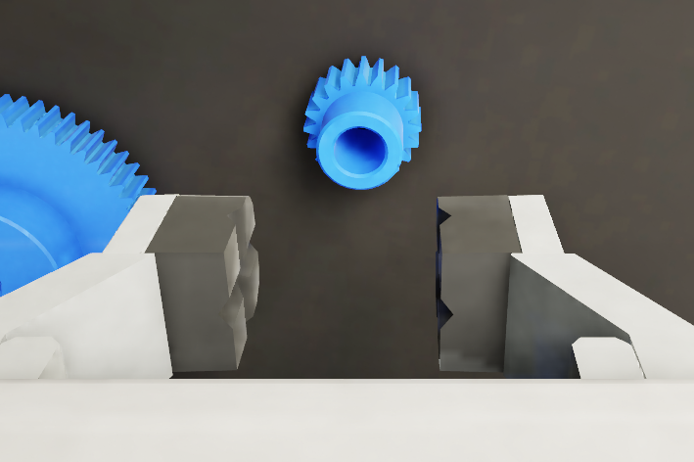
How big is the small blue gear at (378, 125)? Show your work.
Physical span ≈ 2.2 cm
Edges: (305, 114), (419, 131)
Apparent span = √((419 − 305)² + (131 − 114)²) = 115 px
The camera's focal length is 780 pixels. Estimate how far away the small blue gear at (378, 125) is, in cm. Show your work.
Distance = focal length × physical span / apparent span = 780 × 2.2 / 115 = 14.9 cm
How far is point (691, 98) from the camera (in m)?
0.155
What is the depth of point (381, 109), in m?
0.138
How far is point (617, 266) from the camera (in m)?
0.172
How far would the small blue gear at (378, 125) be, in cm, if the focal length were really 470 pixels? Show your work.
Distance = focal length × physical span / apparent span = 470 × 2.2 / 115 = 9.0 cm
